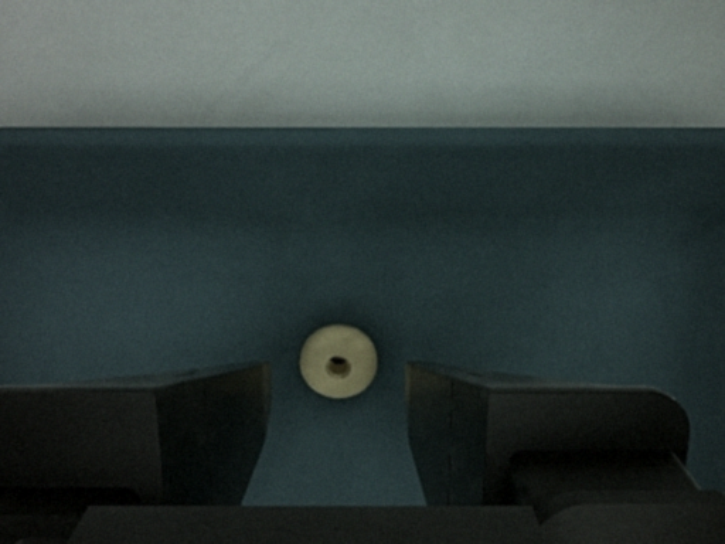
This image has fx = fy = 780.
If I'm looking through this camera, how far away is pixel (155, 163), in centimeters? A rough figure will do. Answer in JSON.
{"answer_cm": 16}
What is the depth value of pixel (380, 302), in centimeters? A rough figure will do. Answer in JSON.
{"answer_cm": 19}
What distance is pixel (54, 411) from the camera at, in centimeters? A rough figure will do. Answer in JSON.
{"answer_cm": 11}
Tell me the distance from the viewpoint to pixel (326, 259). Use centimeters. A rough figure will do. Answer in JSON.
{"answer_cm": 18}
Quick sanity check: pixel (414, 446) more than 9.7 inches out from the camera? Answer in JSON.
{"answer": false}
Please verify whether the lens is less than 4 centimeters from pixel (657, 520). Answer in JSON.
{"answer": false}
